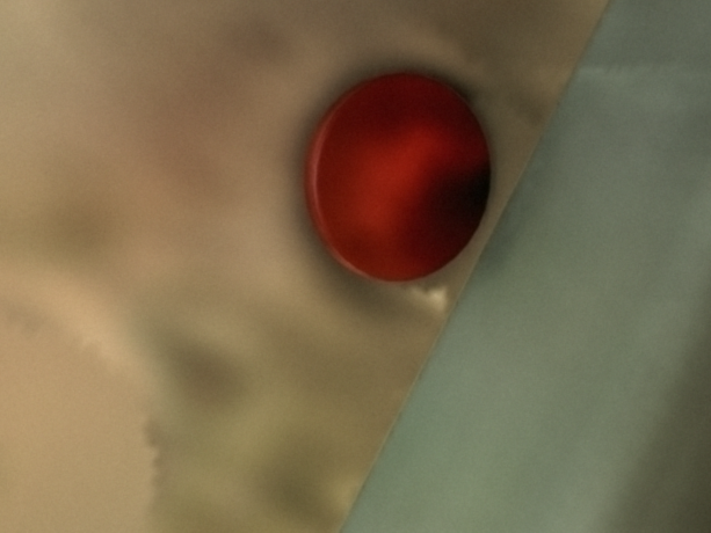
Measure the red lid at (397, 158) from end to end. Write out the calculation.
Actual size ≈ 7.3 cm
Edge pixels: (397, 71), (397, 281)
Apparent size = 281 - 71 = 210 px
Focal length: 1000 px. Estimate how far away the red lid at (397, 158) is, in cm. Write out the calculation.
Depth = focal length × actual size / apparent size = 1000 × 7.3 / 210 = 34.8 cm
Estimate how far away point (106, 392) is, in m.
0.317
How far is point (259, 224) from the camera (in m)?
0.336
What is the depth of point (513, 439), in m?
0.316
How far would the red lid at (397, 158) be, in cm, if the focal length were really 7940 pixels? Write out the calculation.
Depth = focal length × actual size / apparent size = 7940 × 7.3 / 210 = 276.0 cm
